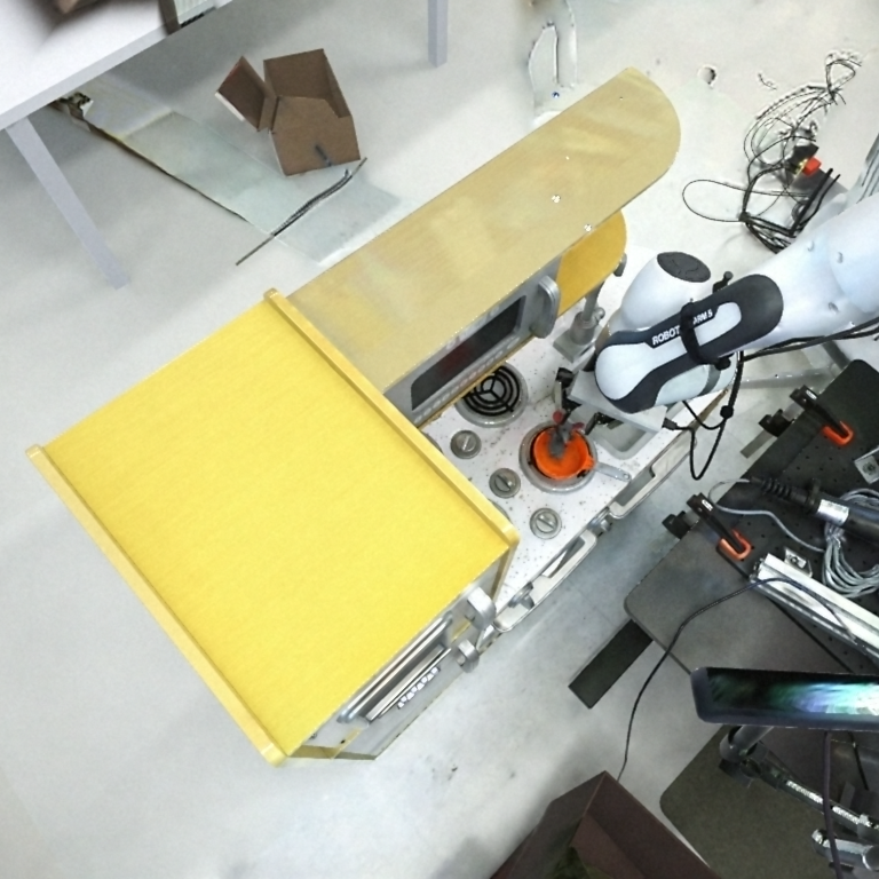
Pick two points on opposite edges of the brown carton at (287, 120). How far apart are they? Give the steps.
True size ≈ 35.2 cm
Opposite edges: (273, 58), (299, 173)
Apparent size = √((299 − 273)² + (173 − 58)²) = 118 px
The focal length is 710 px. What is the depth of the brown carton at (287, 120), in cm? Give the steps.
Distance = focal length × true size / apparent size = 710 × 35.2 / 118 = 211.8 cm
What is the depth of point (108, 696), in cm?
151.7
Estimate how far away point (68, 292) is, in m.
1.924
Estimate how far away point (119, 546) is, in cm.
64.6
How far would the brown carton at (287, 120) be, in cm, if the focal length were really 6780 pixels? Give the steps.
Distance = focal length × true size / apparent size = 6780 × 35.2 / 118 = 2022.5 cm
